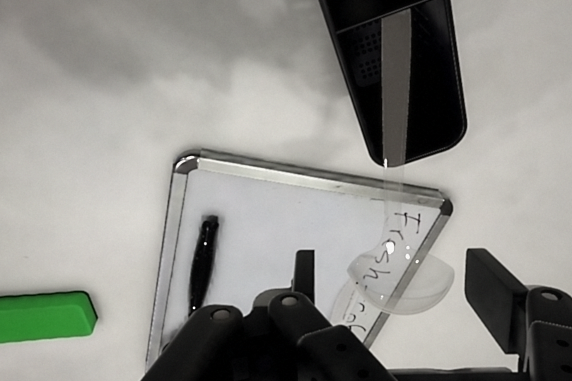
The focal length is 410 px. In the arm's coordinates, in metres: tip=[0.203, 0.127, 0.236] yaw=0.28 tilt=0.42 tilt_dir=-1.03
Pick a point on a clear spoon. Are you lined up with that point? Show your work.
Clear spoon: at (394, 291)
Spot straight below the gripper: (321, 69)
Error right in the picture ≈ 0.026 m
Error up in the picture ≈ -0.080 m
Picture right, in the arm's axes = (cos(yaw), sin(yaw)) = (cos(0.28), sin(0.28)) = (0.961, 0.276)
Picture up, in the arm's axes = (-sin(yaw), cos(yaw)) = (-0.276, 0.961)
Move = error right · picture right + error up · picture up = 0.026 · (0.961, 0.276) + (-0.080) · (-0.276, 0.961) = (0.047, -0.070) m
Target = tip + move = (0.203, 0.127) + (0.047, -0.070) = (0.250, 0.057) m
Distance to move = √(0.047² + (-0.070)²) = 0.084 m
Lined up (within 0.02 m)? 0.084 ≥ 0.02, so no
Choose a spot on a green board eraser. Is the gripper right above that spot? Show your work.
Green board eraser: at (47, 312)
Spot straight below the gripper: (321, 69)
Error right in the picture ≈ -0.284 m
Error up in the picture ≈ -0.246 m
Picture right, in the arm's axes = (cos(yaw), sin(yaw)) = (cos(0.28), sin(0.28)) = (0.961, 0.276)
Picture up, in the arm's axes = (-sin(yaw), cos(yaw)) = (-0.276, 0.961)
Move = error right · picture right + error up · picture up = -0.284 · (0.961, 0.276) + (-0.246) · (-0.276, 0.961) = (-0.205, -0.315) m
Target = tip + move = (0.203, 0.127) + (-0.205, -0.315) = (-0.002, -0.188) m
Distance to move = √((-0.205)² + (-0.315)²) = 0.376 m
Lined up (within 0.02 m)? 0.376 ≥ 0.02, so no
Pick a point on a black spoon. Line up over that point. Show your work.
Black spoon: at (204, 272)
Spot straight below the gripper: (321, 69)
Error right in the picture ≈ -0.119 m
Error up in the picture ≈ -0.203 m
Picture right, in the arm's axes = (cos(yaw), sin(yaw)) = (cos(0.28), sin(0.28)) = (0.961, 0.276)
Picture up, in the arm's axes = (-sin(yaw), cos(yaw)) = (-0.276, 0.961)
Move = error right · picture right + error up · picture up = -0.119 · (0.961, 0.276) + (-0.203) · (-0.276, 0.961) = (-0.058, -0.228) m
Target = tip + move = (0.203, 0.127) + (-0.058, -0.228) = (0.145, -0.101) m
Distance to move = √((-0.058)² + (-0.228)²) = 0.235 m
Already lined up (within 0.02 m)? 0.235 ≥ 0.02, so no
